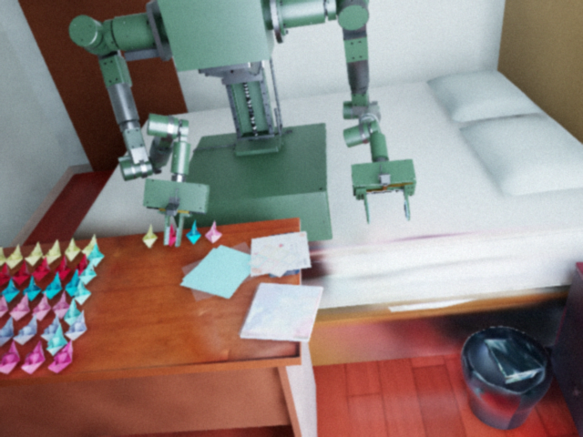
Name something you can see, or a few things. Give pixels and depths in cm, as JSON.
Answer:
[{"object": "bin", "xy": [489, 357], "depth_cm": 156.3}, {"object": "white printed card", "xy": [293, 245], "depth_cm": 119.8}, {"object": "light teal paper sheet", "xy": [218, 276], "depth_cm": 114.8}]

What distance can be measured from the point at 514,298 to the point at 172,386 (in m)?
1.189

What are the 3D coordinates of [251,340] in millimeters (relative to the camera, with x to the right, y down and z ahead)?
(-84, 259, 975)

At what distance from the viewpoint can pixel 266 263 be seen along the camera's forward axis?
45.32 inches

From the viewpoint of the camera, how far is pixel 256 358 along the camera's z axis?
3.074 feet

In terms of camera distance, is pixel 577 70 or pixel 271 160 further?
pixel 577 70

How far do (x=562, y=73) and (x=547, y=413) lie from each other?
1.441 meters

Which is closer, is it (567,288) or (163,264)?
(163,264)

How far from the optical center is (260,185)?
150.7cm

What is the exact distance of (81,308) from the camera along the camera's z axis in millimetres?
1135

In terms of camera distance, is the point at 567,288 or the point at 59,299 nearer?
the point at 59,299

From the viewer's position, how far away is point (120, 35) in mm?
1303

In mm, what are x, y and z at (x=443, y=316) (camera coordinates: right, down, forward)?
(534, 345, 1626)

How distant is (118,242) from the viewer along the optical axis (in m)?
1.345

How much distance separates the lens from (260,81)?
1.576m

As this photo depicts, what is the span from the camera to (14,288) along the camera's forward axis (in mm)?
1228

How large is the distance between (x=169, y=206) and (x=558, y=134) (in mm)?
1541

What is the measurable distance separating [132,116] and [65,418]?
855 millimetres
